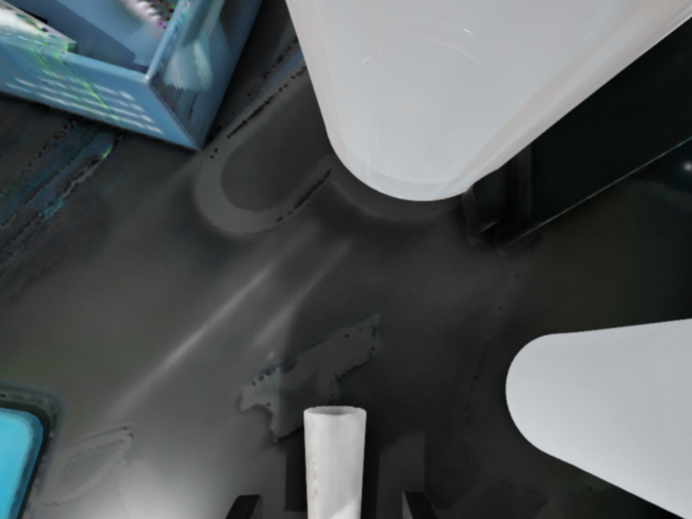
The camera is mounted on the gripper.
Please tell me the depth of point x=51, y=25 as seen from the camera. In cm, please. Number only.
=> 12.4
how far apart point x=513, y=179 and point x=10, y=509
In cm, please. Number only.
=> 17.5
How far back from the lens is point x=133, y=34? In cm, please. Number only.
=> 12.3
